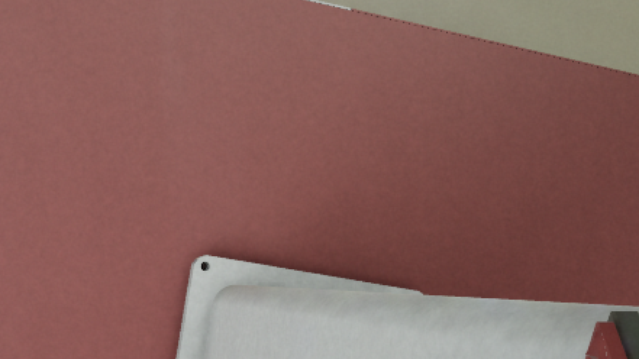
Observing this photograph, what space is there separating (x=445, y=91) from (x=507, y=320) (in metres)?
0.502

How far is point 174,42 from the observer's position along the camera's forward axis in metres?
0.744

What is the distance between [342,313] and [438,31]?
0.398 metres

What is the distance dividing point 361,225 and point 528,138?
0.153 metres

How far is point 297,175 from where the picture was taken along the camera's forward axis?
76.2cm

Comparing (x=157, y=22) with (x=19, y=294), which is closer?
(x=19, y=294)

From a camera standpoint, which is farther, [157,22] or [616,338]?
[157,22]

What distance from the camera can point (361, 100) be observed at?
782 millimetres

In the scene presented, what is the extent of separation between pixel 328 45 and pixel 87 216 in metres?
0.218

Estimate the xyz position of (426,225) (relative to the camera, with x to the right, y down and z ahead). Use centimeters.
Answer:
(8.0, 3.4, 78.9)

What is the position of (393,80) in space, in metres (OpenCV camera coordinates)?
(0.055, -0.074, 0.791)

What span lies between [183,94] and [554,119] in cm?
29.3

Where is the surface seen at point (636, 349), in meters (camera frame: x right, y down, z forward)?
(0.040, 0.021, 0.133)

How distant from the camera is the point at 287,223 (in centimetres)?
75.7

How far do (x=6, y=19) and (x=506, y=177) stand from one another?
389 millimetres

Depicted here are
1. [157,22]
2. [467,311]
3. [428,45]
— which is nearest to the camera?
[467,311]

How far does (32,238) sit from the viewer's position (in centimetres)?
70.2

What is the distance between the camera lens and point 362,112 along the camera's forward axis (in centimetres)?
78.2

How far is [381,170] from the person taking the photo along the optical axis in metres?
0.782

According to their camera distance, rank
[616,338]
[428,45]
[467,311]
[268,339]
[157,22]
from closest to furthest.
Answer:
[616,338] → [467,311] → [268,339] → [157,22] → [428,45]

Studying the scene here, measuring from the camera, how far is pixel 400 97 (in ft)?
2.597

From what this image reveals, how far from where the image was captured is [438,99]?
31.52 inches
